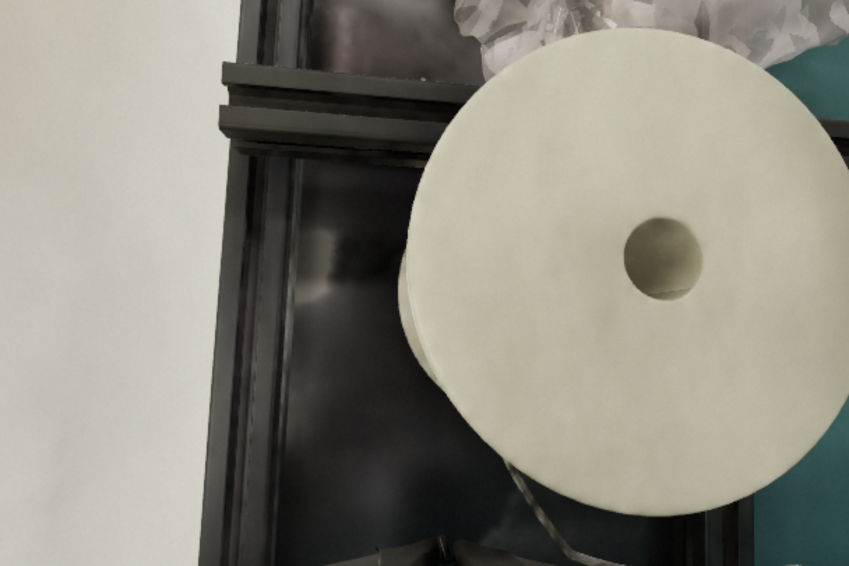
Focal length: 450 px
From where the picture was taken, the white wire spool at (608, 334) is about 88 mm away.
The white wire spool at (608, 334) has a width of 99 mm.
